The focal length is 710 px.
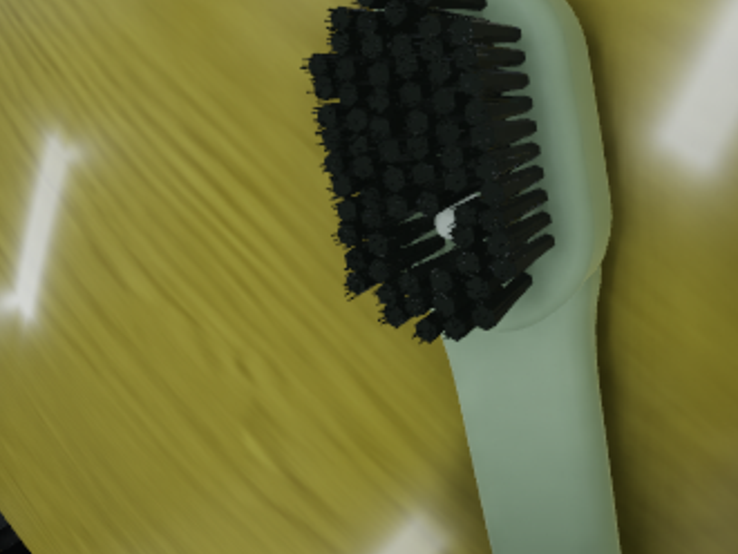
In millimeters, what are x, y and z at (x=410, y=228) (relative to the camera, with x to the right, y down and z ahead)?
(7, -8, 113)

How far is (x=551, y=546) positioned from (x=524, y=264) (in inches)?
2.66

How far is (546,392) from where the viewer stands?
124 millimetres

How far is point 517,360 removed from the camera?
0.12m

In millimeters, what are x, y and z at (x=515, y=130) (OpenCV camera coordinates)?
(21, -21, 100)

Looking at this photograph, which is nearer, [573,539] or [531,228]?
[531,228]

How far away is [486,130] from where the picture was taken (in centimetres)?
9.3

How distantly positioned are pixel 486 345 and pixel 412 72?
0.05m

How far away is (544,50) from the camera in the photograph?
0.10m

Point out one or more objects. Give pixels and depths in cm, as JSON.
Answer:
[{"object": "light green shoe brush", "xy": [488, 90], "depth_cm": 9.5}]

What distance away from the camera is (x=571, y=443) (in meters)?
0.12

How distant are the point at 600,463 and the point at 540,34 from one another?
79 mm

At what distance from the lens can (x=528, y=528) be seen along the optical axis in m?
0.14

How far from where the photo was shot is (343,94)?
104 mm

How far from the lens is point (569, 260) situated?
112 mm

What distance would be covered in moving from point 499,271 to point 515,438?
0.05 metres

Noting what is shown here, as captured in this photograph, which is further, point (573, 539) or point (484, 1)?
point (573, 539)
